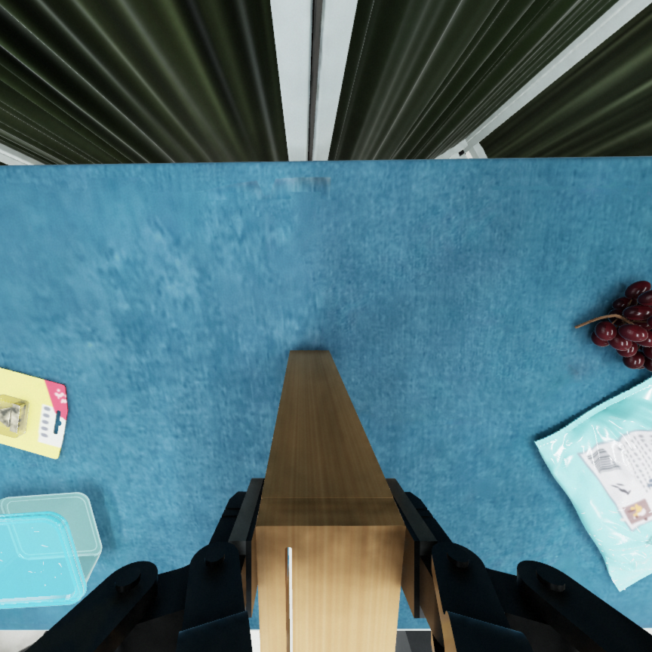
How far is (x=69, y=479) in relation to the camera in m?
0.298

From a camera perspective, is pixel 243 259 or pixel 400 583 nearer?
pixel 400 583

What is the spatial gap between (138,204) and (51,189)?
0.297ft

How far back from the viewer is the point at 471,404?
1.101 feet

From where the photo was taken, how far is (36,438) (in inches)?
11.23

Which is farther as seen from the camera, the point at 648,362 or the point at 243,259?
the point at 648,362

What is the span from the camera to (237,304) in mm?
292

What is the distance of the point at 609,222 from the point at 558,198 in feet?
0.206

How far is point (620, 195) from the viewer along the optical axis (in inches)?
12.52

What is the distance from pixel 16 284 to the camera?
26.5 centimetres

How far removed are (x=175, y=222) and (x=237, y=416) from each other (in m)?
0.231

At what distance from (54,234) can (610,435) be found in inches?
26.02

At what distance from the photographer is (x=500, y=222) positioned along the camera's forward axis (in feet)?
1.015

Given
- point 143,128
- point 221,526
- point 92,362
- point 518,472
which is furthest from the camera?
point 518,472

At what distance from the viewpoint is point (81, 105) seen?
27.6 cm

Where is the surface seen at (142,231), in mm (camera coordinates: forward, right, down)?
(272, -202, -100)

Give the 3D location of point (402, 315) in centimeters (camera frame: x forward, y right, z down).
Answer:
(31.3, 8.2, -0.9)
